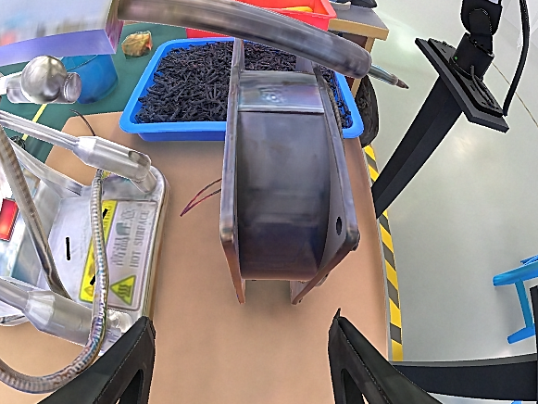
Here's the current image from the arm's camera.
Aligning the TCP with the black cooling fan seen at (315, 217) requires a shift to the right.
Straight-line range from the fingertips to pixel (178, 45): 33 cm.
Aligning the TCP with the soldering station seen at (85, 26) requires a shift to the left.
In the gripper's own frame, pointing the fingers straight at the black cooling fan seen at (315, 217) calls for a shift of 2 cm right and 4 cm up.
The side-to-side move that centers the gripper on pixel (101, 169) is 10 cm left.
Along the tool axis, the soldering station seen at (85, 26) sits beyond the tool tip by 1 cm.
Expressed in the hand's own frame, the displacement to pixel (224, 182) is 0 cm left, 6 cm up and 1 cm forward.
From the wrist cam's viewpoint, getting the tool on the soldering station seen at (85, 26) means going up.
